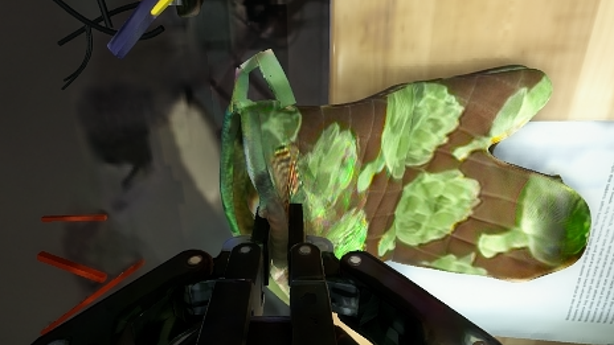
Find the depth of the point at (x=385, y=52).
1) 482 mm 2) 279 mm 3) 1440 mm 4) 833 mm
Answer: 2
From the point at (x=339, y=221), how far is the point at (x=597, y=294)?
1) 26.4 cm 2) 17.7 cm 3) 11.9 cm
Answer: 1
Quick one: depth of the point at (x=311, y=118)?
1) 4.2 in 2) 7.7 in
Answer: 2
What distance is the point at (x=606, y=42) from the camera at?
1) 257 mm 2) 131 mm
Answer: 1
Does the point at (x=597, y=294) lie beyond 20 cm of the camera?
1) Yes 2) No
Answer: 1
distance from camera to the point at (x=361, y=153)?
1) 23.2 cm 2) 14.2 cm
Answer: 1
